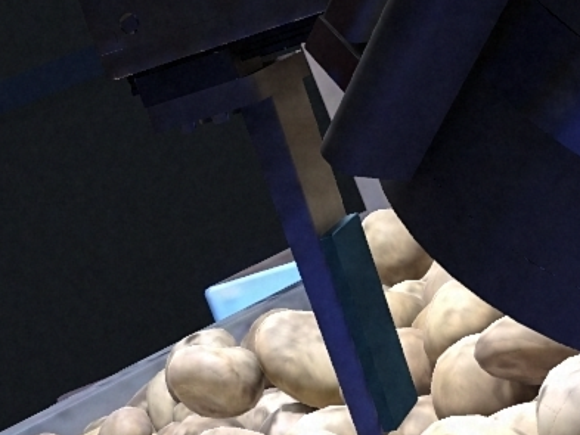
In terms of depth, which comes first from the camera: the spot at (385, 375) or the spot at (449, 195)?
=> spot at (449, 195)
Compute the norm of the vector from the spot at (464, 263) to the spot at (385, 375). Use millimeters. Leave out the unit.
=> 155
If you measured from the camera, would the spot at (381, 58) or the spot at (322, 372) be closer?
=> spot at (381, 58)
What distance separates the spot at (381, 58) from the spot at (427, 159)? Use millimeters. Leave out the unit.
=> 21
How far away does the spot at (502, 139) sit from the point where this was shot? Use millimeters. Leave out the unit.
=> 223
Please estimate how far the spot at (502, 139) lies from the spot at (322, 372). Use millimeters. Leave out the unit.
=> 589
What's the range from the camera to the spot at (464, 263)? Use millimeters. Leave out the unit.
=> 232
